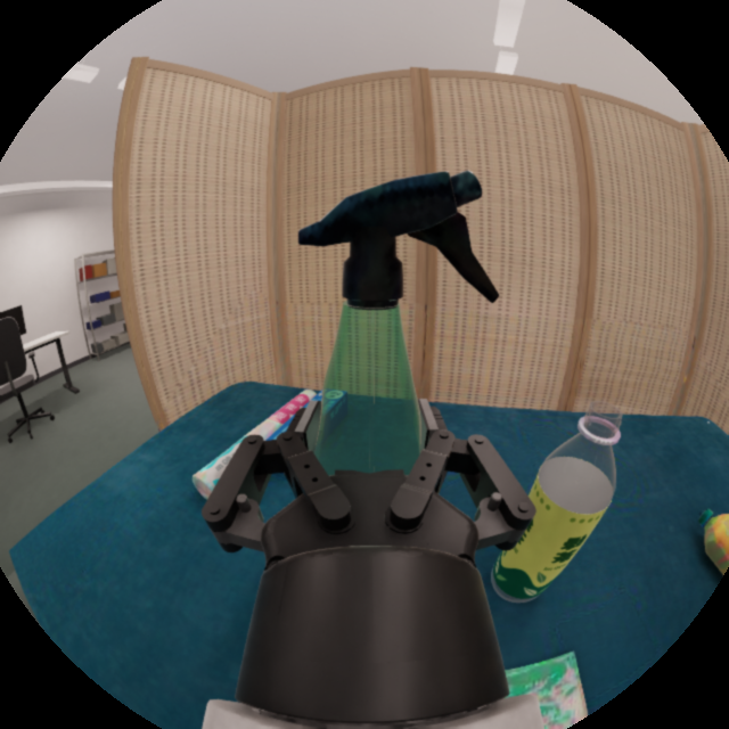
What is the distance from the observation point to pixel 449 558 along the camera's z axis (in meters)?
0.06

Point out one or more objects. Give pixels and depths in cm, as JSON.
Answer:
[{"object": "clear drink bottle", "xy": [580, 483], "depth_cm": 13.8}, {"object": "green spray bottle", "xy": [368, 386], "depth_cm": 13.8}]

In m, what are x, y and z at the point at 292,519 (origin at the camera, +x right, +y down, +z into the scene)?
(-0.027, 0.059, 0.096)

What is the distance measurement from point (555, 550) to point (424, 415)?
0.15 metres

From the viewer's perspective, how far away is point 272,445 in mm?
143

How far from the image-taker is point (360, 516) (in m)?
0.10

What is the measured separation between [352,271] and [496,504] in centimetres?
12.0

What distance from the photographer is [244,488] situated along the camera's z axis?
112 mm

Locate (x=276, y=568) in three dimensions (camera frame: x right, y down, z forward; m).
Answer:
(-0.024, 0.056, 0.063)

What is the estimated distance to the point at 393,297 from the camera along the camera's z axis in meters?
0.13

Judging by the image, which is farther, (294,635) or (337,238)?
(337,238)

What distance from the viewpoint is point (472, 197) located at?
0.371 feet

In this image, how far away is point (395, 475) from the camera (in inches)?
4.72

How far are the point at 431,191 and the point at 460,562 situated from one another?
139mm

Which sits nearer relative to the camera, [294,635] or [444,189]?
[294,635]

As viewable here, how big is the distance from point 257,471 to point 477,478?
11.8 centimetres

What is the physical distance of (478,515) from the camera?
0.346 feet

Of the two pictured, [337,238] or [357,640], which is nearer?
[357,640]
